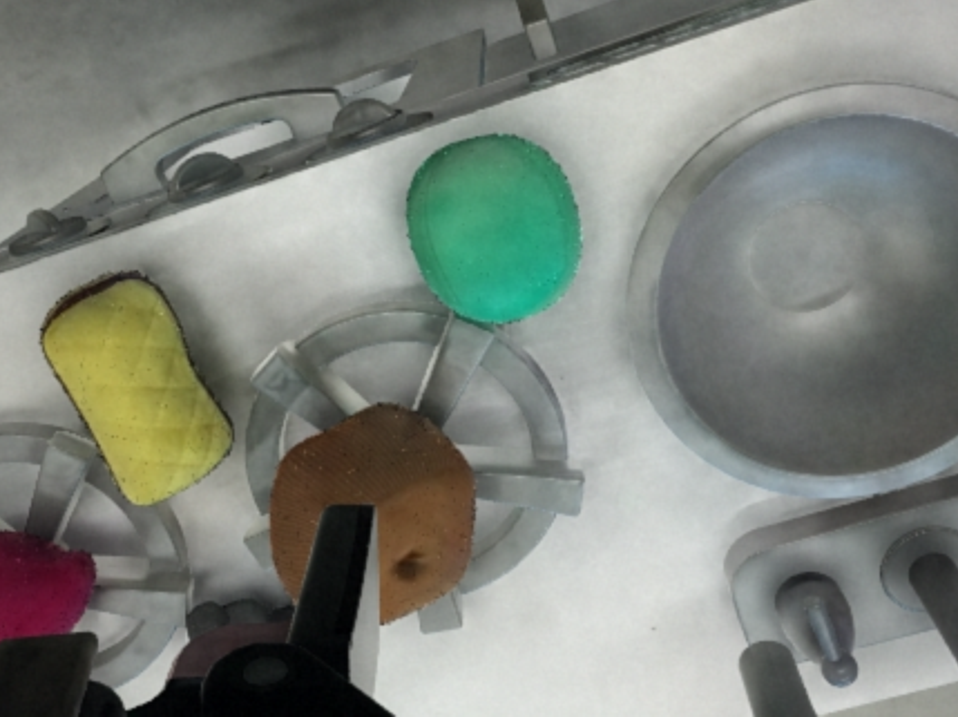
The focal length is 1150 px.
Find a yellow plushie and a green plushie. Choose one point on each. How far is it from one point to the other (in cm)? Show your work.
Yellow plushie: pixel (139, 398), depth ~ 42.3 cm
Green plushie: pixel (514, 222), depth ~ 39.1 cm
Difference in the image plane ~ 14.9 cm
Depth difference = 42.3 - 39.1 = 3.2 cm
Straight-line distance = sqrt(difference in the image plane**2 + depth difference**2) = sqrt(14.9**2 + 3.2**2) = 15.2 cm
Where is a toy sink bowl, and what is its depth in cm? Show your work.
Location: (818, 220)
Opposite edges: (816, 87), (816, 497)
Size in the image = 497 - 87 = 410 px
Physical size ~ 16.2 cm
Depth = focal length * physical size / size in the image = 1150 * 16.2 / 410 = 45.4 cm
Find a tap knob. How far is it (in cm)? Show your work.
Location: (811, 617)
Opposite edges: (793, 644), (852, 614)
Size in the image = sqrt((852 - 793)**2 + (644 - 614)**2) = 66 px
Physical size ~ 2.6 cm
Depth = focal length * physical size / size in the image = 1150 * 2.6 / 66 = 45.3 cm
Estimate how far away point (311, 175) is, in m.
0.444
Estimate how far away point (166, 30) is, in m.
0.872
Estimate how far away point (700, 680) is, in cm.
50.6
